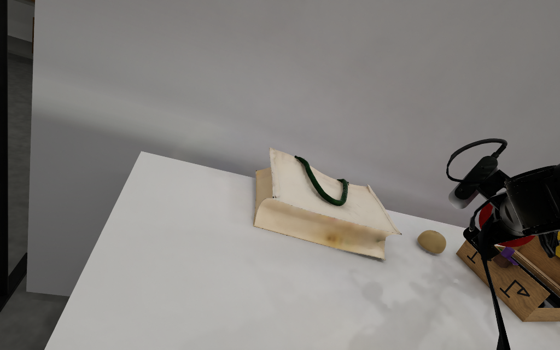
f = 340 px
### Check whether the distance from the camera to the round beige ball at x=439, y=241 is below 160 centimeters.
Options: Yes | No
Yes

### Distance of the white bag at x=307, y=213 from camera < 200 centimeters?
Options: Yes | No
Yes

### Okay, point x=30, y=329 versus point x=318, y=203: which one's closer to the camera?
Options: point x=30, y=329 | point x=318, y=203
point x=318, y=203

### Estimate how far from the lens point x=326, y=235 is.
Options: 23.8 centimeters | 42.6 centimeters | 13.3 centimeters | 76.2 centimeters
76.2 centimeters

